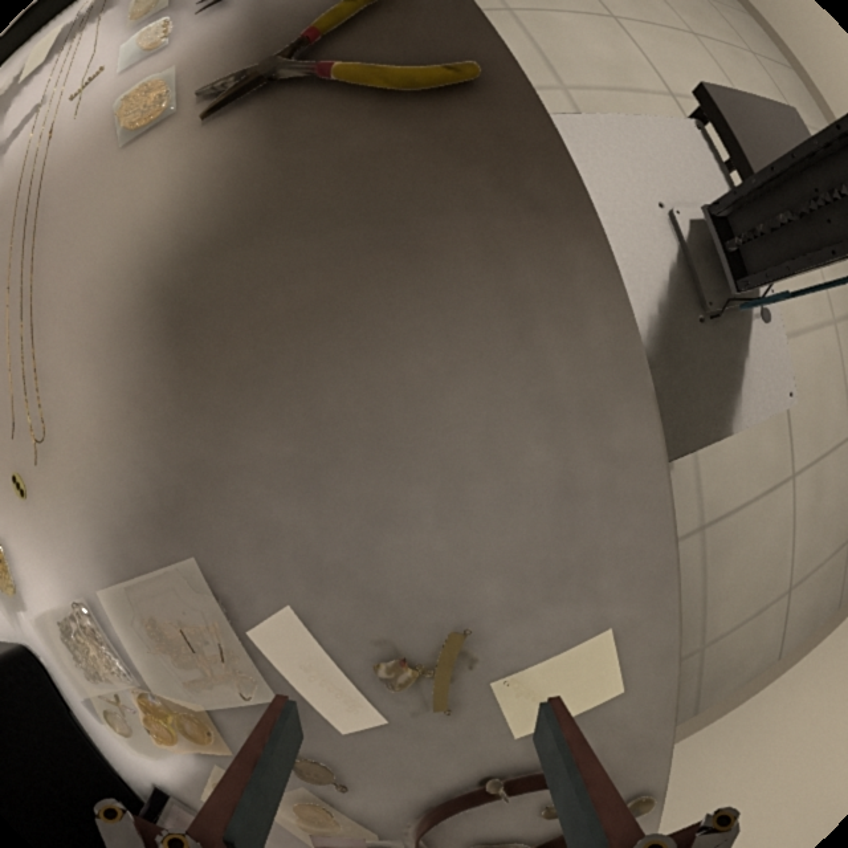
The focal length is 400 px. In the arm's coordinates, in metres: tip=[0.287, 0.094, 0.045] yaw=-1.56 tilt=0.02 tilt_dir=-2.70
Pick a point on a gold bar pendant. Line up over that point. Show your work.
Gold bar pendant: pixel (441, 694)
Going straight down, the gripper lands at: (418, 677)
Gap right in the image: about 0.010 m
Gap up in the image: about -0.008 m
Image right, in the arm's axes = (cos(yaw), sin(yaw)) = (cos(-1.56), sin(-1.56)) = (0.011, -1.000)
Image up, in the arm's axes = (-sin(yaw), cos(yaw)) = (1.000, 0.011)
Move = gap right * image right + gap up * image up = 0.010 * (0.011, -1.000) + (-0.008) * (1.000, 0.011) = (-0.008, -0.010) m
New position = tip + move = (0.287, 0.094) + (-0.008, -0.010) = (0.279, 0.084) m
Length of the move = sqrt((-0.008)^2 + (-0.010)^2) = 0.013 m
Lined up already (within 0.02 m)? 0.013 < 0.02, so yes
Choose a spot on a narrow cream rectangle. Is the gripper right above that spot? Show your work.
Narrow cream rectangle: pixel (300, 660)
Going straight down, the gripper lands at: (418, 677)
Gap right in the image: about -0.045 m
Gap up in the image: about 0.007 m
Image right, in the arm's axes = (cos(yaw), sin(yaw)) = (cos(-1.56), sin(-1.56)) = (0.011, -1.000)
Image up, in the arm's axes = (-sin(yaw), cos(yaw)) = (1.000, 0.011)
Move = gap right * image right + gap up * image up = -0.045 * (0.011, -1.000) + 0.007 * (1.000, 0.011) = (0.007, 0.045) m
New position = tip + move = (0.287, 0.094) + (0.007, 0.045) = (0.294, 0.139) m
Length of the move = sqrt(0.007^2 + 0.045^2) = 0.046 m
Lined up (within 0.02 m)? 0.046 >= 0.02, so no
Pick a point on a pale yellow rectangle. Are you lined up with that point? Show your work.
Pale yellow rectangle: pixel (587, 663)
Going straight down, the gripper lands at: (418, 677)
Gap right in the image: about 0.069 m
Gap up in the image: about 0.002 m
Image right, in the arm's axes = (cos(yaw), sin(yaw)) = (cos(-1.56), sin(-1.56)) = (0.011, -1.000)
Image up, in the arm's axes = (-sin(yaw), cos(yaw)) = (1.000, 0.011)
Move = gap right * image right + gap up * image up = 0.069 * (0.011, -1.000) + 0.002 * (1.000, 0.011) = (0.003, -0.069) m
New position = tip + move = (0.287, 0.094) + (0.003, -0.069) = (0.290, 0.025) m
Length of the move = sqrt(0.003^2 + (-0.069)^2) = 0.069 m
Lined up (within 0.02 m)? 0.069 >= 0.02, so no
